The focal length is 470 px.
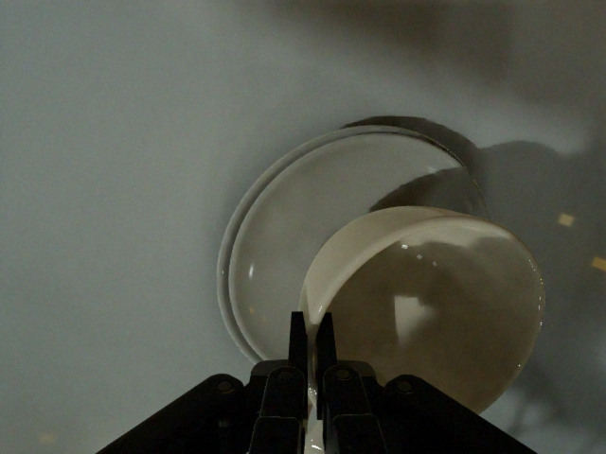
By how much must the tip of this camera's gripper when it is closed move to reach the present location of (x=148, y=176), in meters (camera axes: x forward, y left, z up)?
(0.038, 0.079, 0.068)

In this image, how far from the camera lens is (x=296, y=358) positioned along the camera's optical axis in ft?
0.522

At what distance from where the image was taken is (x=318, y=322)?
170 millimetres

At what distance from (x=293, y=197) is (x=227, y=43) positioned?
78 mm

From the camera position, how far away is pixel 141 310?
254 mm

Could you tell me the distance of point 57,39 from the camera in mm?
202

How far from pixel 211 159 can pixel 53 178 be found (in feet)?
0.240

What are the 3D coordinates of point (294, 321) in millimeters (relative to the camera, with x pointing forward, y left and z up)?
(181, 3, -36)

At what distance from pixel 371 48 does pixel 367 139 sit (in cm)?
5.0

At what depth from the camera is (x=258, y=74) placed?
0.749 feet

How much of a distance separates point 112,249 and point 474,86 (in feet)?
0.691

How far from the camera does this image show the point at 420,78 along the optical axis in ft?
0.820

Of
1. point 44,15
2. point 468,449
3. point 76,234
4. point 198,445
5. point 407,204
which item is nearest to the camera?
point 468,449

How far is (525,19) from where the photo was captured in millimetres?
254

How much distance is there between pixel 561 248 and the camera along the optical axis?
1.035 feet

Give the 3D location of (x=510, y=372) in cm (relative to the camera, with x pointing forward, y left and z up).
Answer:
(21.0, -9.2, -6.4)

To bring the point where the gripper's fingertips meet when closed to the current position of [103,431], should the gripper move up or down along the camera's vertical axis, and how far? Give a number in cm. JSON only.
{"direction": "down", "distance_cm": 7.5}

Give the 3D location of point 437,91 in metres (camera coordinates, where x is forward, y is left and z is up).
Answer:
(0.255, -0.073, 0.073)

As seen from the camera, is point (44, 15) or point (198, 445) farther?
point (44, 15)

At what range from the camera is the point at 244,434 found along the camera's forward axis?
0.464 feet

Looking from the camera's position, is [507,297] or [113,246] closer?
[507,297]

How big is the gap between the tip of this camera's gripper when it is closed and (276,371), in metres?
0.046

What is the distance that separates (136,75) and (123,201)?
2.39 inches

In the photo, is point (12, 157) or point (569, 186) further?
point (569, 186)

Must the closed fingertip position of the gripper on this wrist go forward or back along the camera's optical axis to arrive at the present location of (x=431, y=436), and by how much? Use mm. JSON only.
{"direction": "back", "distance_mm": 50}

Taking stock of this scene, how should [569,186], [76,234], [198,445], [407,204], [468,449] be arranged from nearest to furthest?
[468,449]
[198,445]
[76,234]
[407,204]
[569,186]
